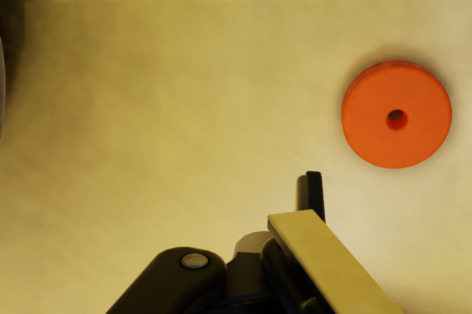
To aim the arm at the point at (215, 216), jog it 6.3 centimetres to the left and 3.4 centimetres down.
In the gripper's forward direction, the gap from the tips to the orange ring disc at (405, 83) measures 4.7 centimetres.
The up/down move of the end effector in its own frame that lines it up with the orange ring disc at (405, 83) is 2.1 centimetres up.
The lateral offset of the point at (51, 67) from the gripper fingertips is 11.8 centimetres to the left.
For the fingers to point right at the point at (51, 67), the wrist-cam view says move up.
